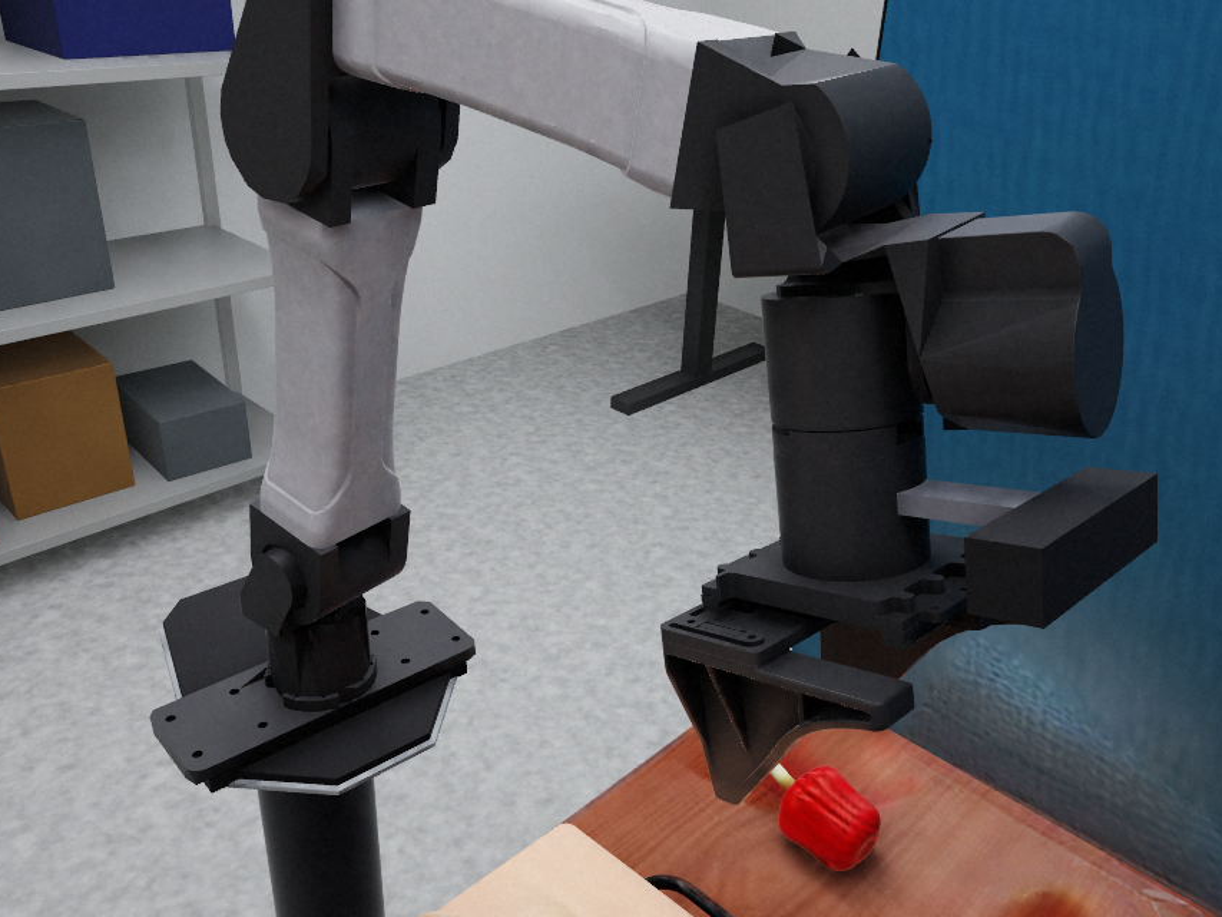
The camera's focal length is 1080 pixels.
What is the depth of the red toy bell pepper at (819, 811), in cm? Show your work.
Actual size: about 4.7 cm
Edge pixels: (792, 840), (848, 783)
Apparent size = sqrt((848 - 792)^2 + (840 - 783)^2) = 80 px
Distance from the camera = focal length * actual size / apparent size = 1080 * 4.7 / 80 = 63.5 cm
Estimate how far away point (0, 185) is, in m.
1.874
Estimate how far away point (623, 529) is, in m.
2.446
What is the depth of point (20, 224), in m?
1.919
